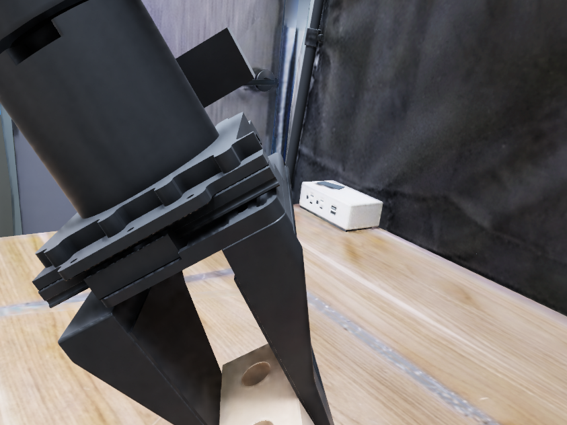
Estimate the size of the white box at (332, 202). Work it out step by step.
True span ≈ 15.3 cm
Edge pixels: (301, 189), (379, 223)
Span in pixels = √((379 - 301)² + (223 - 189)²) = 85 px
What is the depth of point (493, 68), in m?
0.754
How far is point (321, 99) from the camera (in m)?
1.104
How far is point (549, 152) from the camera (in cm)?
69.9
